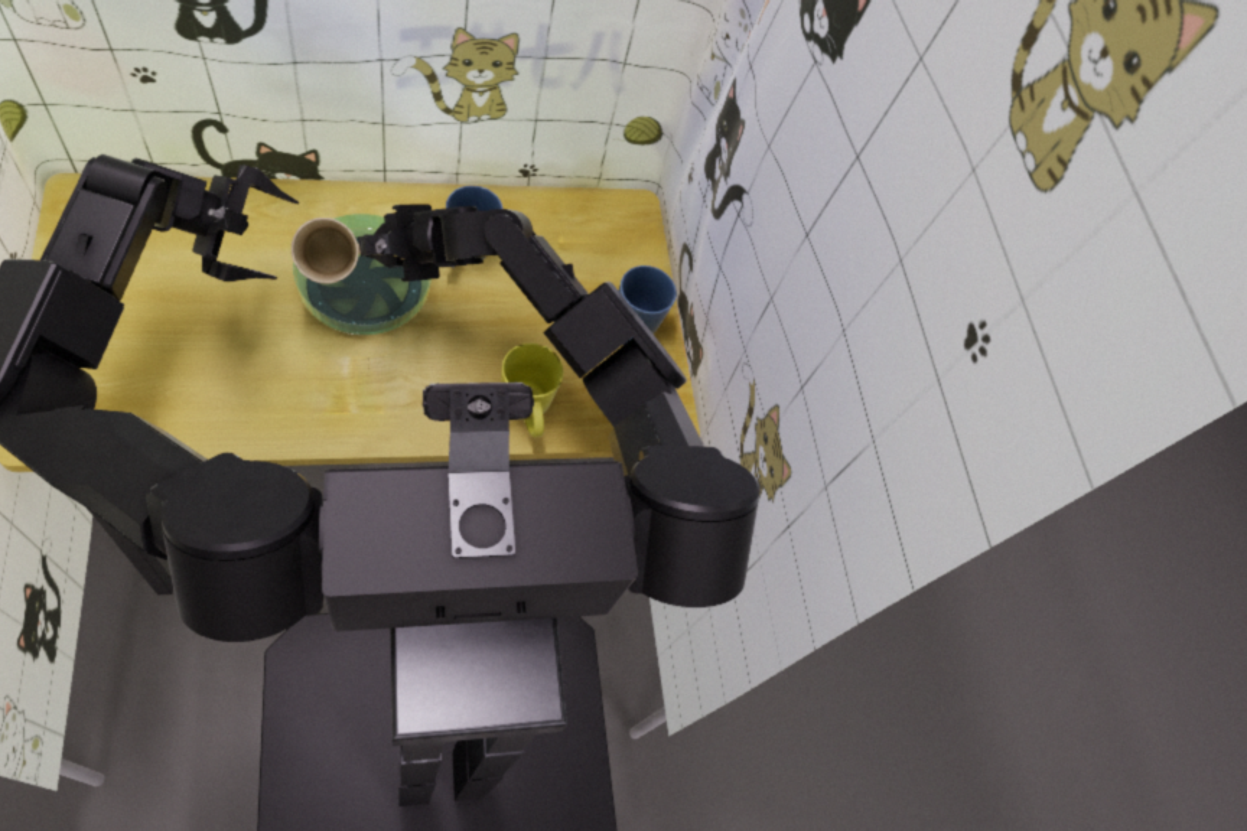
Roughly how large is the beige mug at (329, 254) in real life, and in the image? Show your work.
Real span ≈ 8.9 cm
Edges: (301, 226), (349, 274)
Span in pixels = sqrt((349 - 301)^2 + (274 - 226)^2) = 68 px
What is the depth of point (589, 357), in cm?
116.7
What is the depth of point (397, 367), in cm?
139.2
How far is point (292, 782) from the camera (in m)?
1.567
